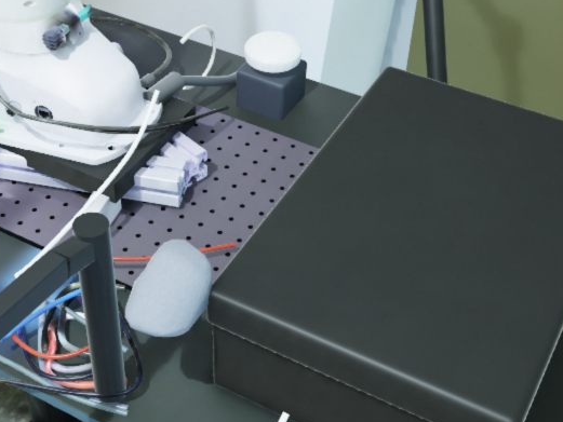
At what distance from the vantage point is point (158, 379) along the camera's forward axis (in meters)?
0.93

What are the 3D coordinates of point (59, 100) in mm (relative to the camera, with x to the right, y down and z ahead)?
(-243, -121, 1035)

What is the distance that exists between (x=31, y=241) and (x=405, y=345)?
464mm

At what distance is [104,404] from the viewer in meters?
0.90

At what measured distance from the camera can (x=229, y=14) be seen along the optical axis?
1.85 metres

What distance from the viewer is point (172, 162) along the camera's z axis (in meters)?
1.08

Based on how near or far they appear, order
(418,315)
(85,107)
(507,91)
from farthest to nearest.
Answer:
(507,91), (85,107), (418,315)

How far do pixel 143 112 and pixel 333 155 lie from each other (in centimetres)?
26.5

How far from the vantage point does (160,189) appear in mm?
1071

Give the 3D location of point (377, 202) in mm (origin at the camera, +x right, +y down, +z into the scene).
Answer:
(93, -8, 922)

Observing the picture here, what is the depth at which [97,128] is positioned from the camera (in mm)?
1013

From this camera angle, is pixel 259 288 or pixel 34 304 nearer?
pixel 34 304

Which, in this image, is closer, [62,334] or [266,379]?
[266,379]

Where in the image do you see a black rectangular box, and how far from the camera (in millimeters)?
(430, 253), 875 millimeters

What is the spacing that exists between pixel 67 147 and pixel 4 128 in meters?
0.08

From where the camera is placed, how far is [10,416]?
69.50 inches

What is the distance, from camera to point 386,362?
781 mm

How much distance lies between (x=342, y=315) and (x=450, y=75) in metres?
1.48
